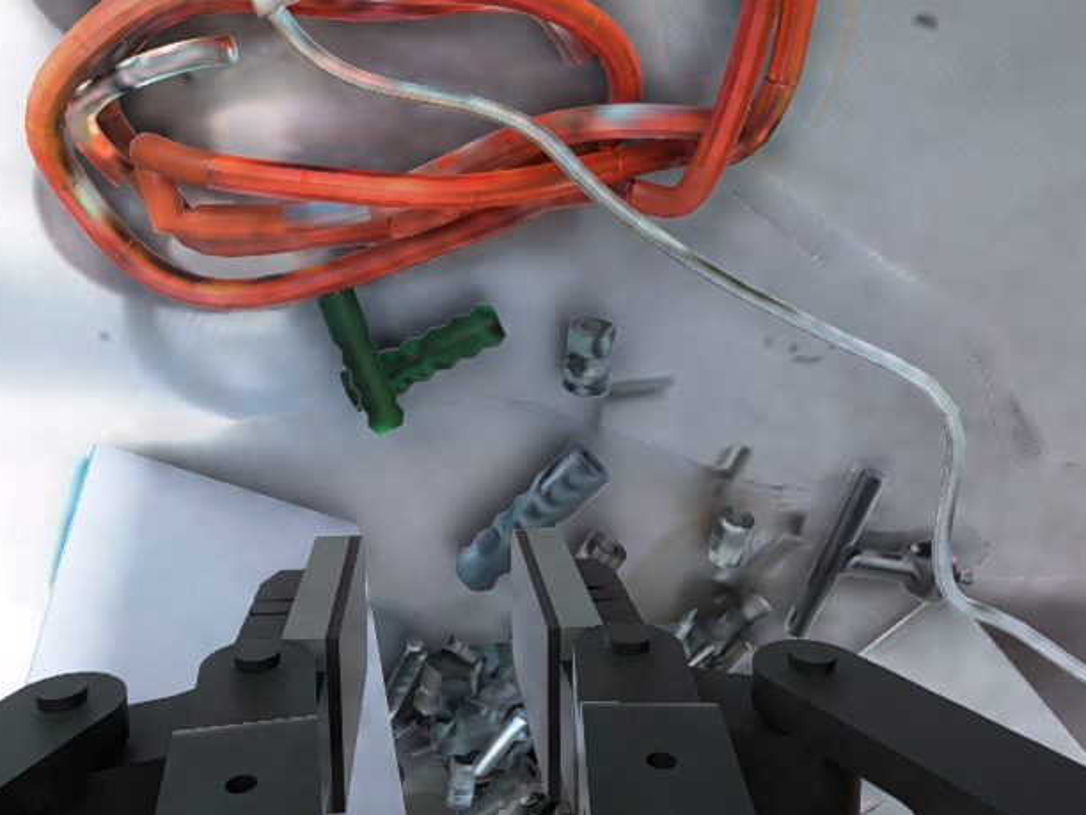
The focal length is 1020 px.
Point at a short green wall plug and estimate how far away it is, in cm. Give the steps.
Position in the image: (384, 403)
Opposite edges: (333, 293), (391, 429)
Span in pixels = √((391 − 333)² + (429 − 293)²) = 148 px
Physical span ≈ 2.9 cm
Depth = focal length × physical span ÷ span in pixels = 1020 × 2.9 ÷ 148 = 20.0 cm
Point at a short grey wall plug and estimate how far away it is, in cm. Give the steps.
Position in the image: (579, 379)
Opposite edges: (581, 397), (594, 317)
Span in pixels = √((594 − 581)² + (397 − 317)²) = 81 px
Physical span ≈ 1.7 cm
Depth = focal length × physical span ÷ span in pixels = 1020 × 1.7 ÷ 81 = 21.4 cm
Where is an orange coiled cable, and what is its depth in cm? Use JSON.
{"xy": [352, 213], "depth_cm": 19.0}
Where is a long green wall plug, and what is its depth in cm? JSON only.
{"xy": [478, 329], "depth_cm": 20.9}
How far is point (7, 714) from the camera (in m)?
0.098
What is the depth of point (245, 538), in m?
0.212
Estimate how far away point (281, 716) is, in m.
0.097
